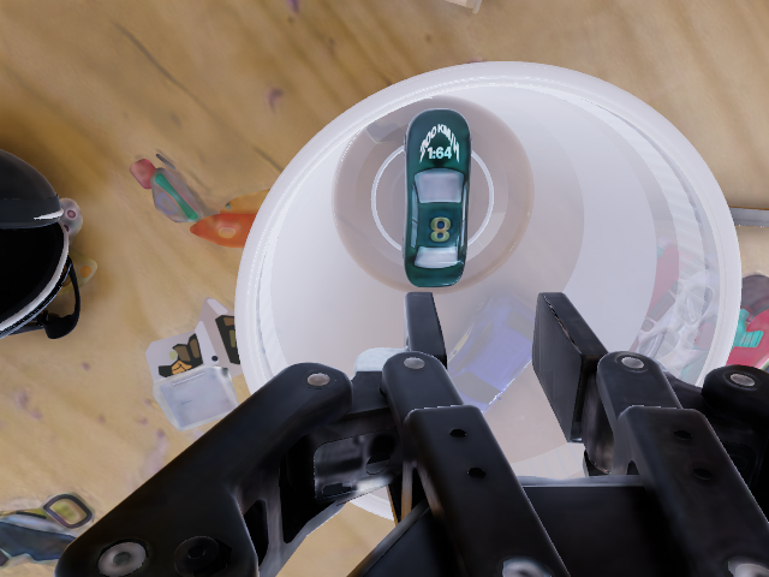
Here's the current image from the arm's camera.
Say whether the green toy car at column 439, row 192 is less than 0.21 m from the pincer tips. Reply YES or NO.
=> YES
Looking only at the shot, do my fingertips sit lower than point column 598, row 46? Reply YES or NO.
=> YES
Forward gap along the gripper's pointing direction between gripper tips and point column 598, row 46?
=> around 0.120 m
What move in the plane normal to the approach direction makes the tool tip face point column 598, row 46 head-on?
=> right 0.063 m, up 0.067 m
